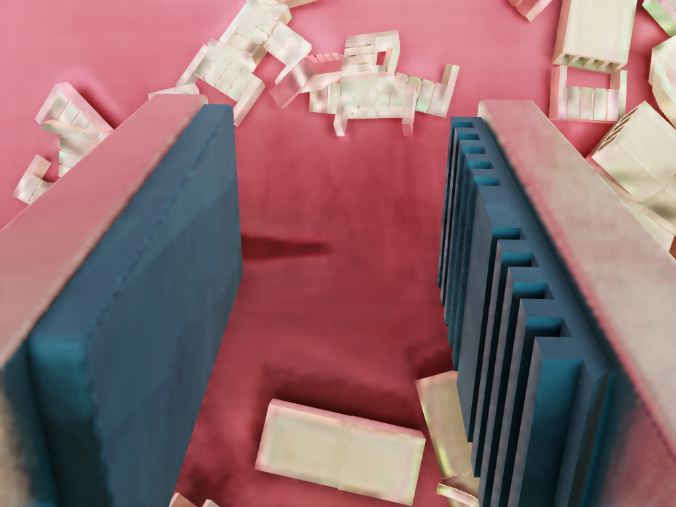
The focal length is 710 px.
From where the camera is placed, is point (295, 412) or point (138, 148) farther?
point (295, 412)

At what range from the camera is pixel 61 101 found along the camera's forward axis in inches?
4.24

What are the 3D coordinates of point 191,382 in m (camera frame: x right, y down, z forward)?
(-0.012, 0.011, 0.060)

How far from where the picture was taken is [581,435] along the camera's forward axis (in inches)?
1.43

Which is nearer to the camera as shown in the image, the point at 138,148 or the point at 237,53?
the point at 138,148

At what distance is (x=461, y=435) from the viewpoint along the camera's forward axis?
103mm

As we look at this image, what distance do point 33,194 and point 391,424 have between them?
0.216 ft

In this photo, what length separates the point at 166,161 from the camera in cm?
6.0

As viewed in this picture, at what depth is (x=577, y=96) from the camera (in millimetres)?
109

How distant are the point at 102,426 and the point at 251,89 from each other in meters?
0.08

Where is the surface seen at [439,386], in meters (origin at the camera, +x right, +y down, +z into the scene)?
(0.015, 0.020, 0.105)

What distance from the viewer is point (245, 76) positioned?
4.35 inches

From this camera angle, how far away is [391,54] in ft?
0.35

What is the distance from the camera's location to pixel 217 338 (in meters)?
0.07

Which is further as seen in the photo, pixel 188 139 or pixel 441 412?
pixel 441 412

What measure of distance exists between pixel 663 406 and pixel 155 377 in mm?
33

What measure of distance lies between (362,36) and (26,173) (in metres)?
0.06
